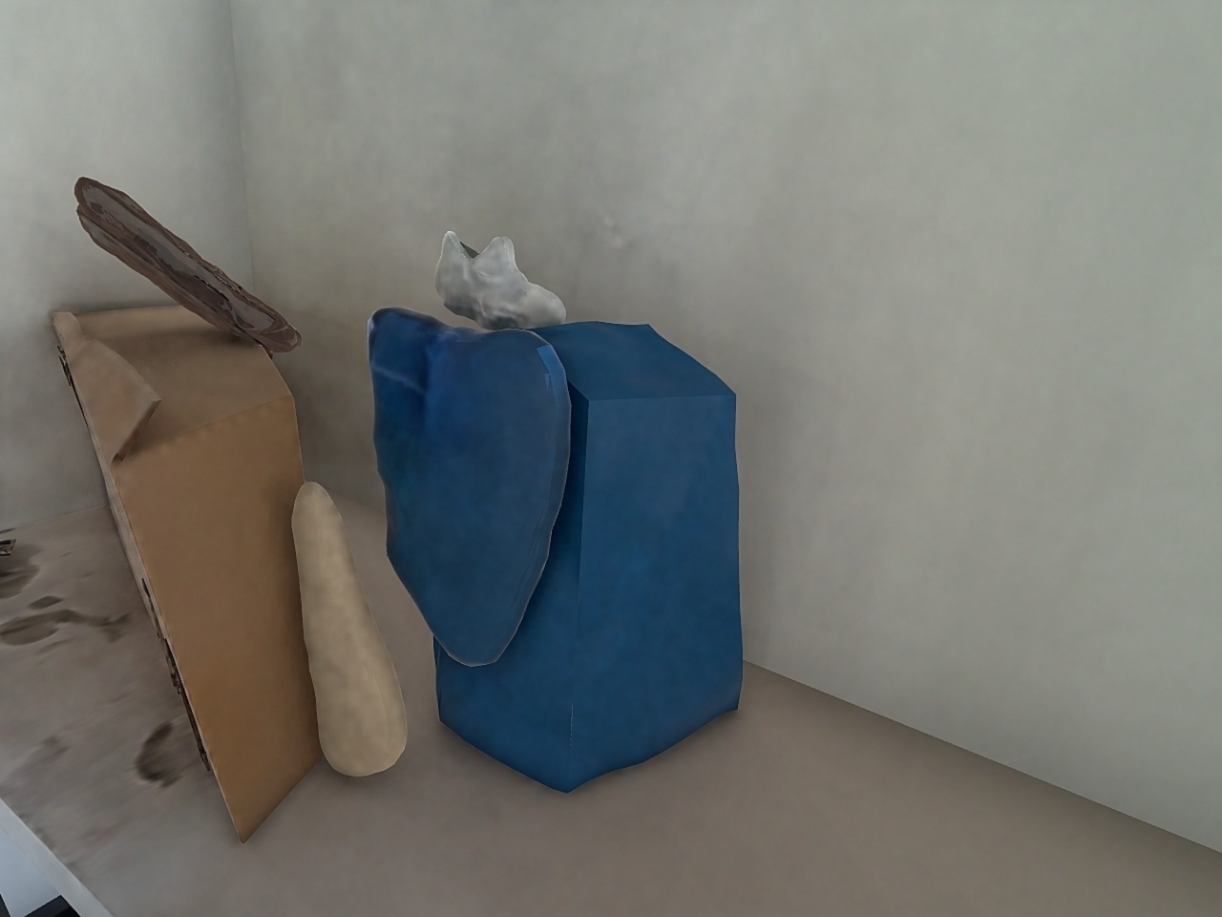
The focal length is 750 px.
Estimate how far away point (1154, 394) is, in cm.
27.1
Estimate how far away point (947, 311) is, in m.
0.30
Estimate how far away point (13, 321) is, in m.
0.47
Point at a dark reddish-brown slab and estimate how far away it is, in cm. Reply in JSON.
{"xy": [172, 267], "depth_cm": 37.8}
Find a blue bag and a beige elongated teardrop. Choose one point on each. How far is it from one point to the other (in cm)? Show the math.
Blue bag: pixel (501, 511), depth ≈ 25.0 cm
Beige elongated teardrop: pixel (362, 668), depth ≈ 26.7 cm
Gap in the image plane ≈ 7.7 cm
Depth gap = 26.7 − 25.0 = 1.7 cm
Total distance = √(gap in the image plane² + depth gap²) = √(7.7² + 1.7²) = 7.9 cm
